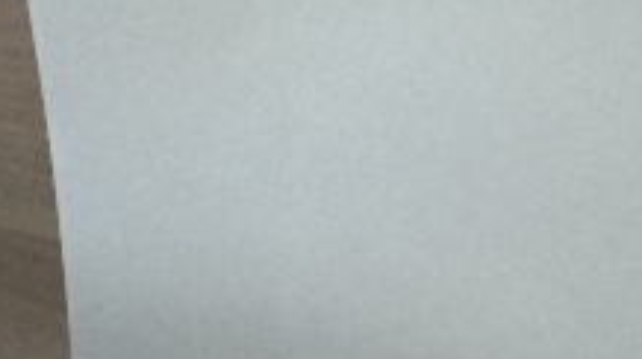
The distance from the camera to point (x=404, y=313) comes out to 32.7 cm.
Point (x=351, y=272) is at a depth of 33.3 cm.
From the camera's viewpoint, the closer of point (x=245, y=328) and point (x=561, y=348) is point (x=561, y=348).
Point (x=351, y=219) lies at a distance from point (x=404, y=313) of about 1.9 cm.
Looking through the camera, point (x=204, y=354) is about 36.1 cm away.
Along the camera's viewing axis, point (x=101, y=27) is 34.5 cm out.
Point (x=351, y=219) is at a depth of 32.9 cm.
